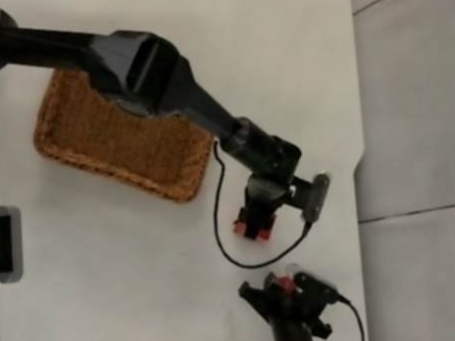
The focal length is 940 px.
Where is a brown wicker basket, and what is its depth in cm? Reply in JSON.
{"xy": [175, 191], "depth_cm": 159.5}
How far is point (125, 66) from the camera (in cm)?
118.7
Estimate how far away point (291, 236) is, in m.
1.71
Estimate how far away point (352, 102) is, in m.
1.81
